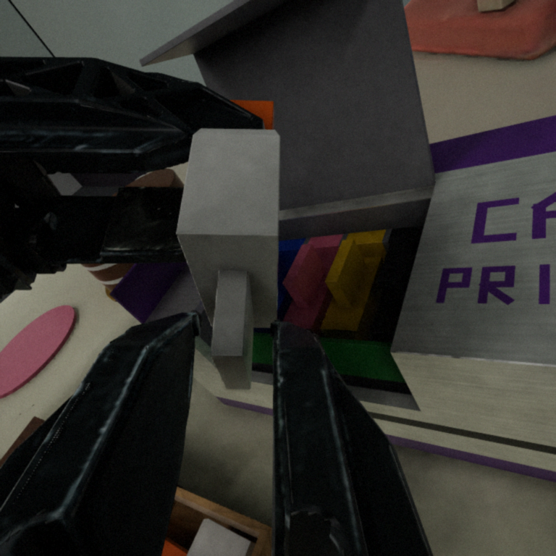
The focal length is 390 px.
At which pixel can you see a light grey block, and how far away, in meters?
(224, 259), 0.075 meters

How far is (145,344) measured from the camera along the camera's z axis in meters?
0.057

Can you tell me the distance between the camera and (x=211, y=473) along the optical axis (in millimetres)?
216

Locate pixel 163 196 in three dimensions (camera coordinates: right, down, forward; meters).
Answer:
(-0.039, -0.028, 0.133)

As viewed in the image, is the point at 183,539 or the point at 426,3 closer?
the point at 183,539

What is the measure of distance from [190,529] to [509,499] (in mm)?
145

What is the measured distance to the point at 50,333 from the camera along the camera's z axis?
1.432ft

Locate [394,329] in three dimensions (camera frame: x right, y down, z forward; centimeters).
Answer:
(4.6, 2.1, 15.4)

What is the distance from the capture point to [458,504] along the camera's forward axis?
153 mm

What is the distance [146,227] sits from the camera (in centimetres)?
12.7

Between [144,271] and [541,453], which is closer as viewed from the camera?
[541,453]

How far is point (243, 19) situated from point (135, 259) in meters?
0.108

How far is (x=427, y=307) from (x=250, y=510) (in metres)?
0.139

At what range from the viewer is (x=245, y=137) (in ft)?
0.260

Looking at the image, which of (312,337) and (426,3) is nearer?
(312,337)

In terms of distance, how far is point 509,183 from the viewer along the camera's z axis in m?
0.145

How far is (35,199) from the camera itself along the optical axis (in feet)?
0.428

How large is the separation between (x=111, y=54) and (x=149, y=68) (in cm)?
23.8
